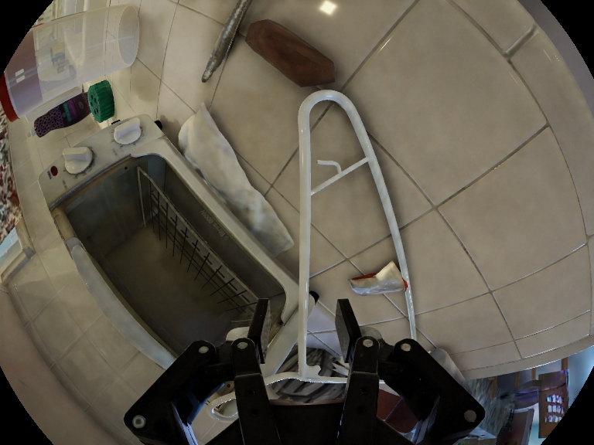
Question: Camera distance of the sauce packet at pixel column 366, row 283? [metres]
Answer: Approximately 0.229 metres.

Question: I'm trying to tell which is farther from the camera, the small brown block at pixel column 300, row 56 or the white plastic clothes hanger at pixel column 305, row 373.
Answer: The white plastic clothes hanger.

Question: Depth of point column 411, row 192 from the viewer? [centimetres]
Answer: Approximately 15.6 centimetres.

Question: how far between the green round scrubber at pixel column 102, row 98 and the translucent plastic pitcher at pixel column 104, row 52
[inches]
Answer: Approximately 8.6 inches.

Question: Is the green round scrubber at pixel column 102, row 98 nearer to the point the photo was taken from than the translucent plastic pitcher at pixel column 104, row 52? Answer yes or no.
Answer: No.

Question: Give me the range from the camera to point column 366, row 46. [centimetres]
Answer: Approximately 11.1 centimetres.

